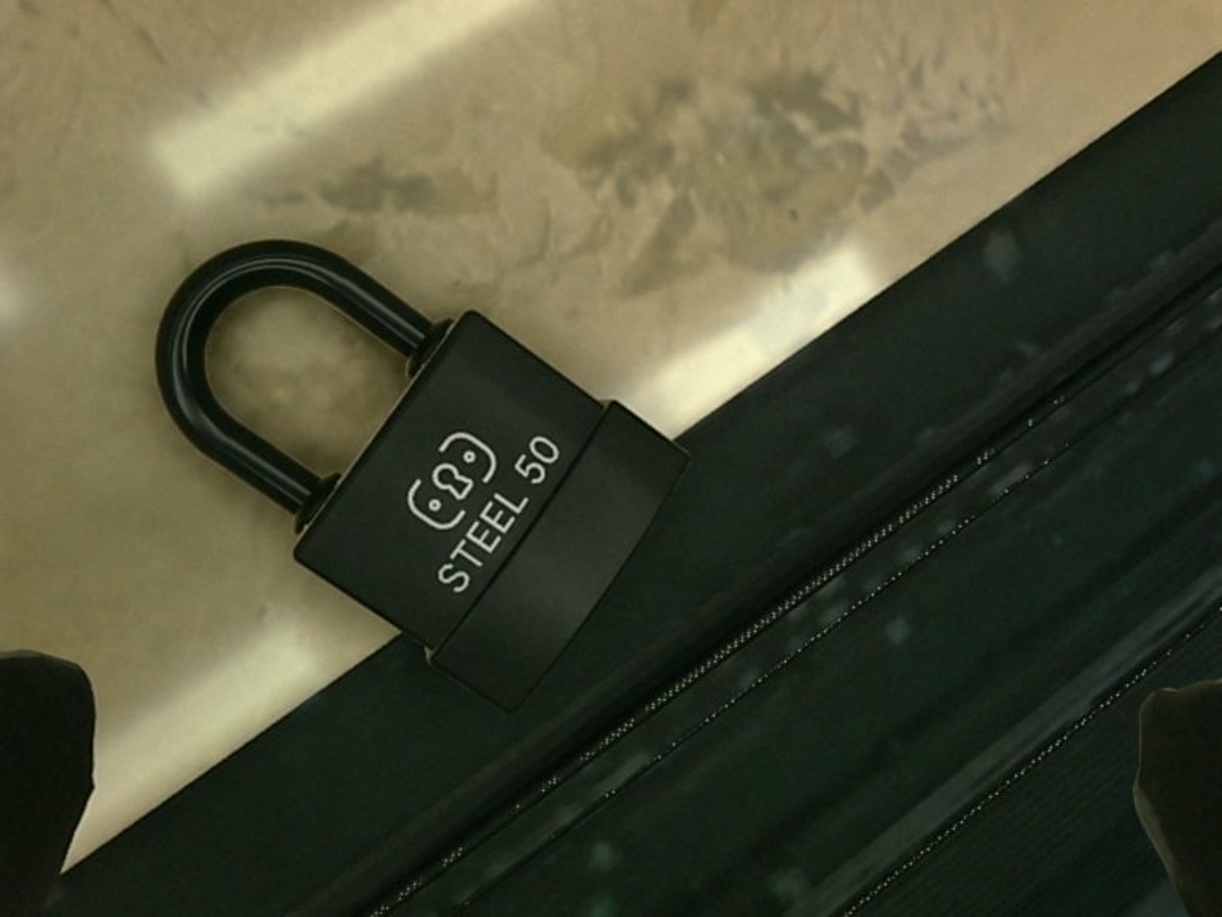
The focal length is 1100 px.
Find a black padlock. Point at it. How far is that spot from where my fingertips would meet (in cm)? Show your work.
Where the fingertips would meet: at (594, 657), depth: about 8.5 cm
Black padlock: at (463, 554), depth: about 18.6 cm
Ahead = object depth - fingertip depth = 18.6 - 8.5 = 10.1 cm
Right of the fingertips: about -2.4 cm
Down from the fingertips: about 0.1 cm
Straight-line distance = sqrt(ahead^2 + right^2 + down^2) = sqrt(10.1^2 + (-2.4)^2 + 0.1^2) = 10.4 cm
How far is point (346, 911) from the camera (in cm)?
21.7
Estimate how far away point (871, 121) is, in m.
0.226
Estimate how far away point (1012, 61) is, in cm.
23.3
